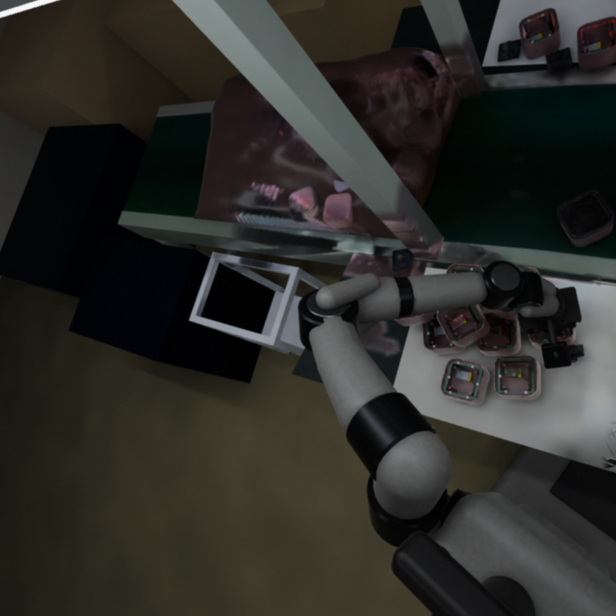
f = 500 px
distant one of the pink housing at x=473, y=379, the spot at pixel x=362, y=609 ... the spot at pixel x=362, y=609
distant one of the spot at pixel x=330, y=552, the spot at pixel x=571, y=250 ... the spot at pixel x=330, y=552
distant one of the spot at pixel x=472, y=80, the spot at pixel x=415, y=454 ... the spot at pixel x=472, y=80
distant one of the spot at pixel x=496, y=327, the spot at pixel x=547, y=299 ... the spot at pixel x=496, y=327
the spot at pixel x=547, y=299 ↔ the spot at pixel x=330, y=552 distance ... 148 cm
